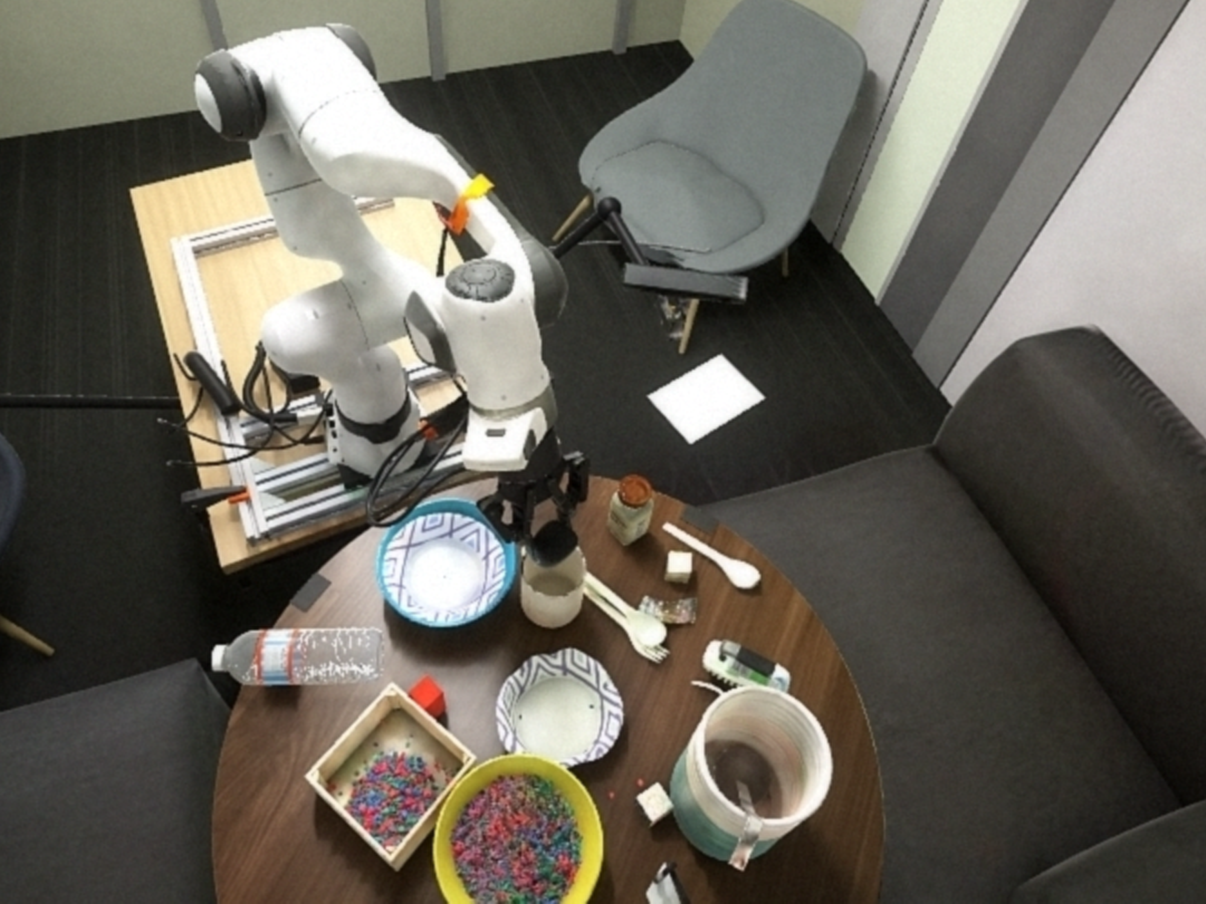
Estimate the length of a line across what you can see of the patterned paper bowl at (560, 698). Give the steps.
Physical size ≈ 14.6 cm
Edge pixels: (498, 725), (619, 695)
Size in the image = √((619 − 498)² + (725 − 695)²) = 125 px
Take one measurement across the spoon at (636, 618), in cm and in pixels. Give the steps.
Physical size ≈ 10.9 cm
Edge pixels: (600, 581), (660, 642)
Size in the image = √((660 − 600)² + (642 − 581)²) = 86 px
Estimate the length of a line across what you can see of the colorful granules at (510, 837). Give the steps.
Physical size ≈ 14.4 cm
Edge pixels: (449, 837), (582, 837)
Size in the image = 582 − 449 = 133 px
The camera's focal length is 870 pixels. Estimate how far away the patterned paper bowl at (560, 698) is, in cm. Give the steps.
Depth = focal length × physical size ÷ size in the image = 870 × 14.6 ÷ 125 = 101.6 cm
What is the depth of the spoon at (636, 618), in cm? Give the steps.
Depth = focal length × physical size ÷ size in the image = 870 × 10.9 ÷ 86 = 110.3 cm
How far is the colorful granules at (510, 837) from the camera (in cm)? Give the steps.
Depth = focal length × physical size ÷ size in the image = 870 × 14.4 ÷ 133 = 94.2 cm
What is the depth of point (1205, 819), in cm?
148.4
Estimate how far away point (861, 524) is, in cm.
198.6
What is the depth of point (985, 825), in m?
1.605
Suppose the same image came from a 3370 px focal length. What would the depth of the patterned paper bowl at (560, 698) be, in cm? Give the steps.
Depth = focal length × physical size ÷ size in the image = 3370 × 14.6 ÷ 125 = 393.6 cm
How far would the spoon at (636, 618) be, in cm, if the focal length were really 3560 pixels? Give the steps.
Depth = focal length × physical size ÷ size in the image = 3560 × 10.9 ÷ 86 = 451.2 cm
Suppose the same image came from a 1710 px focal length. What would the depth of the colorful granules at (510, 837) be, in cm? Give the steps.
Depth = focal length × physical size ÷ size in the image = 1710 × 14.4 ÷ 133 = 185.1 cm
